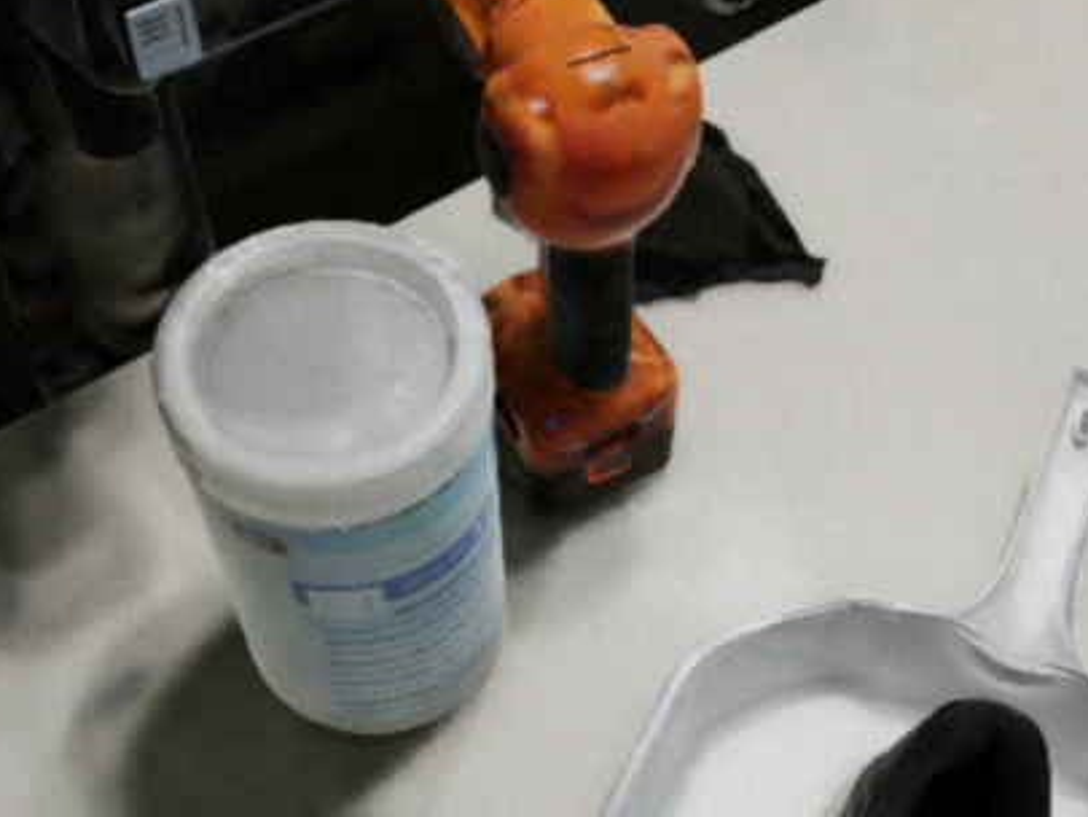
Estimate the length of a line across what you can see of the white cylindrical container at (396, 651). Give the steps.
True span ≈ 10.1 cm
Edges: (239, 617), (502, 561)
Apparent span = √((502 − 239)² + (617 − 561)²) = 269 px
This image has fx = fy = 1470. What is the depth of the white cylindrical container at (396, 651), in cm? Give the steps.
Depth = focal length × true span / apparent span = 1470 × 10.1 / 269 = 55.2 cm
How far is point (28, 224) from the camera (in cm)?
68.3
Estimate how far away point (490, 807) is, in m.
0.596
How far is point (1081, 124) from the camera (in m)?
0.828
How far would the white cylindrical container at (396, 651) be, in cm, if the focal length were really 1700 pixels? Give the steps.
Depth = focal length × true span / apparent span = 1700 × 10.1 / 269 = 63.8 cm
